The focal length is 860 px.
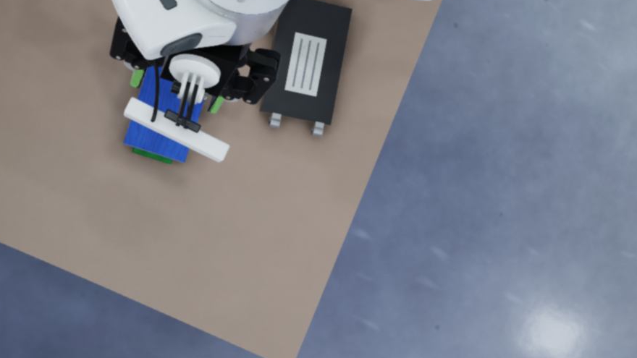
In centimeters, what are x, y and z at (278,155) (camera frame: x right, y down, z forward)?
(-4.2, -2.4, 89.1)

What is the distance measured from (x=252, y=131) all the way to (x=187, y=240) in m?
0.13

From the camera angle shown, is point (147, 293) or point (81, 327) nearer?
point (147, 293)

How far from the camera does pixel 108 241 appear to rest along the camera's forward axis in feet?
2.77

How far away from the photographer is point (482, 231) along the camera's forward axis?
191.5cm

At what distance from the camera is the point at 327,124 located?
894 millimetres

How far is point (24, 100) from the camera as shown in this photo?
823 mm

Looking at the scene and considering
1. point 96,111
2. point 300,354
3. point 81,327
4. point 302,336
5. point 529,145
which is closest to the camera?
point 96,111

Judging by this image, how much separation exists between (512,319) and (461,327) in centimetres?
12.4

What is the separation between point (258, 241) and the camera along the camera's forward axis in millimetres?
884

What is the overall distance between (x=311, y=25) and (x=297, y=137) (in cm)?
11.5

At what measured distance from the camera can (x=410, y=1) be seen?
932mm

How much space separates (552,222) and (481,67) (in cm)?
38.9

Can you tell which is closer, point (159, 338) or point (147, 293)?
point (147, 293)

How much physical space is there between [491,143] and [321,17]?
1108 millimetres

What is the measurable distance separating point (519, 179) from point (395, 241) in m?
0.33

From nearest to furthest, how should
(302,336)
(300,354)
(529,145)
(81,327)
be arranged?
(302,336)
(81,327)
(300,354)
(529,145)

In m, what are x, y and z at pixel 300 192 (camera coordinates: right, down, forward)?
(-0.019, 0.014, 0.897)

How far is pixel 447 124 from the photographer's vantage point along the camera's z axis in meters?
1.90

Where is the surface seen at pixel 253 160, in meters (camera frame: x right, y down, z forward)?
(-0.067, -0.019, 0.884)

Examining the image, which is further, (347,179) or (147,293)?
(347,179)

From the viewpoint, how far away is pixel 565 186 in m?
1.97

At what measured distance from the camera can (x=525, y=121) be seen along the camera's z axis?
1.95 meters
